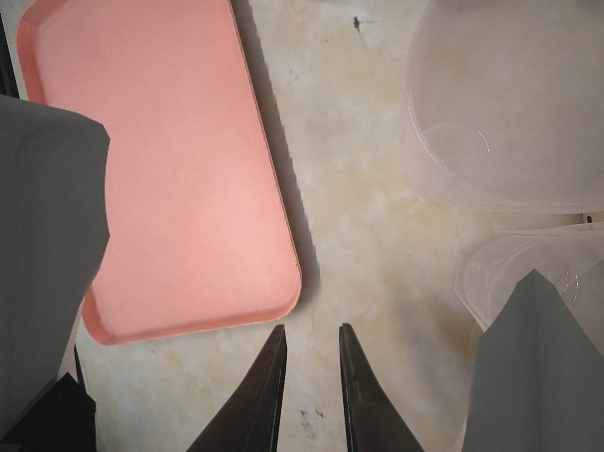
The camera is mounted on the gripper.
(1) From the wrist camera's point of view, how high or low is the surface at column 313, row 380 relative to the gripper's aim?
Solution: Down: 105 mm
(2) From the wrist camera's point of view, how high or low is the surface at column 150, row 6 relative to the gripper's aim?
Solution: Up: 180 mm
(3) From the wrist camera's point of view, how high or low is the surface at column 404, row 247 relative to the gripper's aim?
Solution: Up: 8 mm
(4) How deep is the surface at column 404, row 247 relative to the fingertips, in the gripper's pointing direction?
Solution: 64 mm
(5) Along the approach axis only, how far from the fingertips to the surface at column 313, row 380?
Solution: 26 mm
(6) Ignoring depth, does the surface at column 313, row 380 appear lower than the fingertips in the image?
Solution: Yes
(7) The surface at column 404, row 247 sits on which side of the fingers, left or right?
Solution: Right
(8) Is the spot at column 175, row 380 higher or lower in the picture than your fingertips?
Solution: Lower
